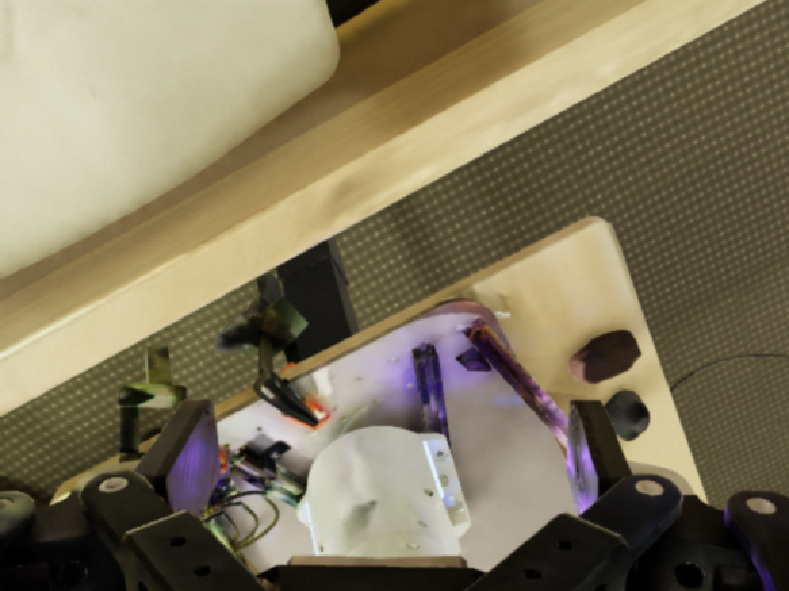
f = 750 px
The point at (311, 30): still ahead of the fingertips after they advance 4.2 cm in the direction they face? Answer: Yes.
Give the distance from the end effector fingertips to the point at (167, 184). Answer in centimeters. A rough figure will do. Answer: Roughly 11 cm.
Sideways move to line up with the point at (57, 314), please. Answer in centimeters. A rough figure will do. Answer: Should be 10 cm left.
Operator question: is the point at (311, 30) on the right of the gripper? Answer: No.
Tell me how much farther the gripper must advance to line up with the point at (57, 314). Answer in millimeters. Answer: About 35 mm, forward only.
